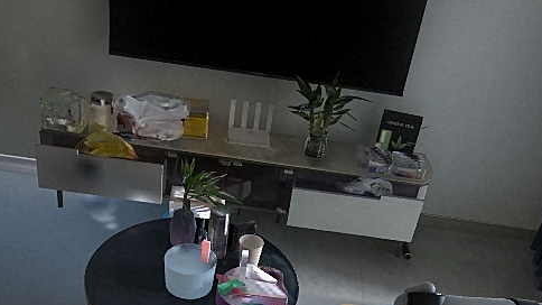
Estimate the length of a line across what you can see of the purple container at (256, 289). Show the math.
Physical size ≈ 23.2 cm
Edge pixels: (217, 288), (286, 291)
Size in the image = √((286 − 217)² + (291 − 288)²) = 69 px
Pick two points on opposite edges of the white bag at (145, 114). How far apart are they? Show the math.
Physical size ≈ 35.1 cm
Edge pixels: (113, 114), (188, 114)
Size in the image = 188 − 113 = 75 px
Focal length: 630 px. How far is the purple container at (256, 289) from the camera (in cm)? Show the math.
Distance from the camera = focal length × physical size ÷ size in the image = 630 × 23.2 ÷ 69 = 211.8 cm
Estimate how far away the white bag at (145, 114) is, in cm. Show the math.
Distance from the camera = focal length × physical size ÷ size in the image = 630 × 35.1 ÷ 75 = 294.8 cm
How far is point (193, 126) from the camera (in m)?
2.966
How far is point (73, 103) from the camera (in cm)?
283.5
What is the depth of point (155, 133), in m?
2.908
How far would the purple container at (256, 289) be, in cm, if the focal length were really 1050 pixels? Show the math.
Distance from the camera = focal length × physical size ÷ size in the image = 1050 × 23.2 ÷ 69 = 353.0 cm
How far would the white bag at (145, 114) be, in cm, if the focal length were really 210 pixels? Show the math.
Distance from the camera = focal length × physical size ÷ size in the image = 210 × 35.1 ÷ 75 = 98.3 cm
